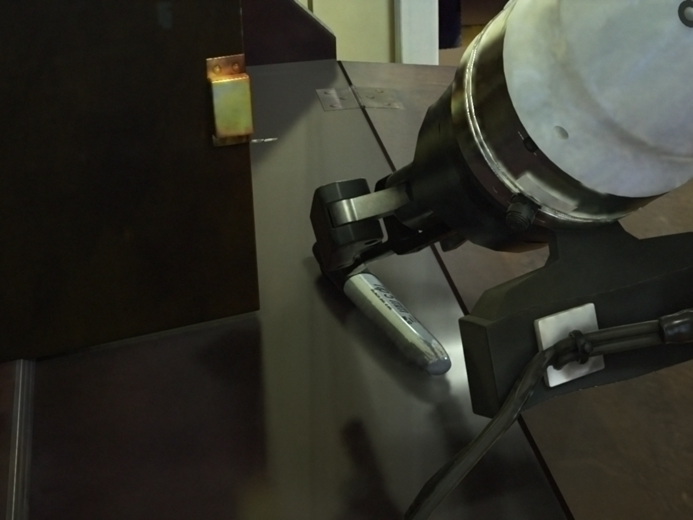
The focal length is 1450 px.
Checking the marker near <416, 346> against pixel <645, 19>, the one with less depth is pixel <645, 19>.
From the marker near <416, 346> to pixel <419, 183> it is 13.1 centimetres.
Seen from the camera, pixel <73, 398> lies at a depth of 68.6 centimetres.
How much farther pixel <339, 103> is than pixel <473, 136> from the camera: 50.1 centimetres.
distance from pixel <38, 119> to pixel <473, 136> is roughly 23.6 centimetres
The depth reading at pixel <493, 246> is 57.8 centimetres.
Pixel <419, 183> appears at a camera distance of 58.3 centimetres.
